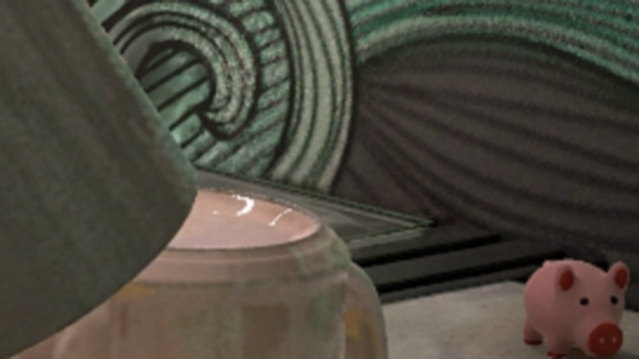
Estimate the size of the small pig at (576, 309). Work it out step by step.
True size: about 3.1 cm
Edges: (526, 309), (622, 309)
Size in the image = 622 - 526 = 96 px
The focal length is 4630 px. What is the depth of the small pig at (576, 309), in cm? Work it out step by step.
Depth = focal length * true size / size in the image = 4630 * 3.1 / 96 = 149.5 cm
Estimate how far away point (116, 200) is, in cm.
95.8
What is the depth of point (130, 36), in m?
1.806
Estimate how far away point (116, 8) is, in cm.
181.1
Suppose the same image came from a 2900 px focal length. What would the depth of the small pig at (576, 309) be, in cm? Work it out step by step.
Depth = focal length * true size / size in the image = 2900 * 3.1 / 96 = 93.6 cm
